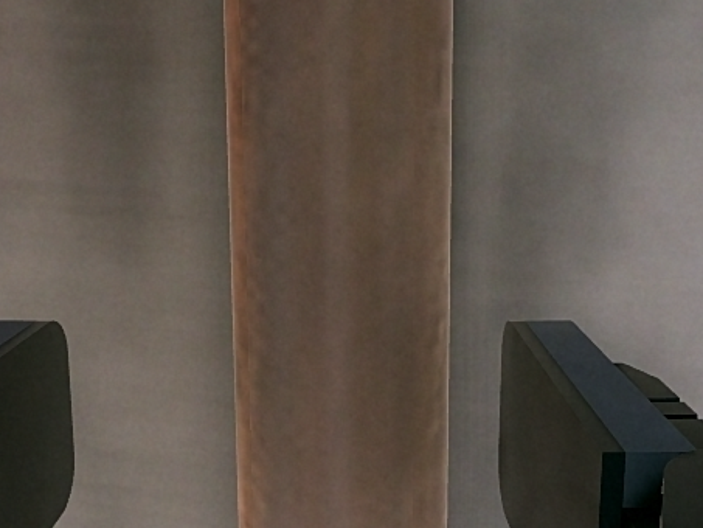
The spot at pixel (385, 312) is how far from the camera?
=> The depth is 0.092 meters.
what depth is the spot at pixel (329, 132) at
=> 0.088 meters.
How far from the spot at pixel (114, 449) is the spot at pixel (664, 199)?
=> Just about 0.088 meters.
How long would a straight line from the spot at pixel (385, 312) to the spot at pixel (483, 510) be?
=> I'd say 0.044 meters.
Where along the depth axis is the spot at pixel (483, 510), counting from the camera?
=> Roughly 0.121 meters from the viewpoint.
